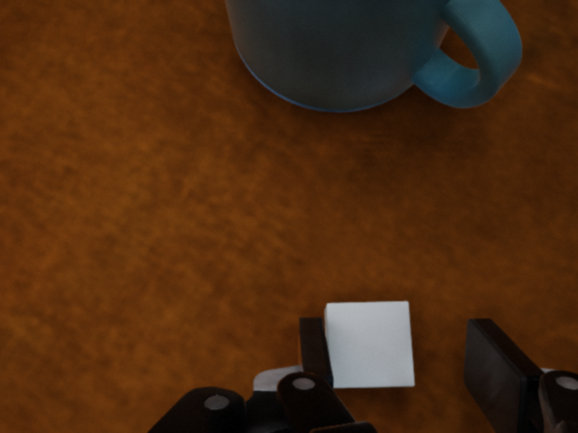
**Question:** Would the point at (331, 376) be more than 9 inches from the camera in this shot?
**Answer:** No.

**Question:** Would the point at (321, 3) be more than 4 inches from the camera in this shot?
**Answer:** Yes.

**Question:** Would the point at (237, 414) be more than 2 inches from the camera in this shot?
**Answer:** Yes.

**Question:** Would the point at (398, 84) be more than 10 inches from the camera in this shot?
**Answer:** No.

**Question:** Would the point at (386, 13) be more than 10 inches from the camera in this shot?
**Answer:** No.

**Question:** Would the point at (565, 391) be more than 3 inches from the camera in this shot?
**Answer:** Yes.

